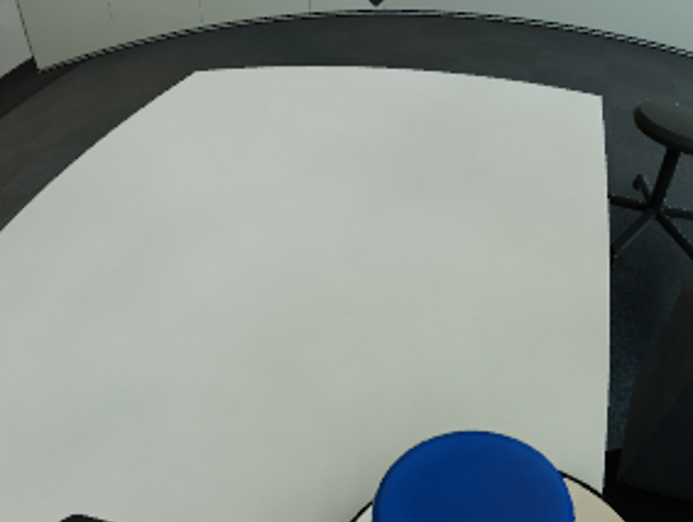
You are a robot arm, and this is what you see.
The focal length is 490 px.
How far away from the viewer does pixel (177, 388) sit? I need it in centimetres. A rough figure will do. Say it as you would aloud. thirty-six centimetres
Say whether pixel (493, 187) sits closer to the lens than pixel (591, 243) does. no
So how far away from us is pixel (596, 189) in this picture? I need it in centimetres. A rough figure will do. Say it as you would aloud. forty-eight centimetres
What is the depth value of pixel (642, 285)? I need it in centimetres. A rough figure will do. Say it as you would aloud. one hundred thirty-five centimetres
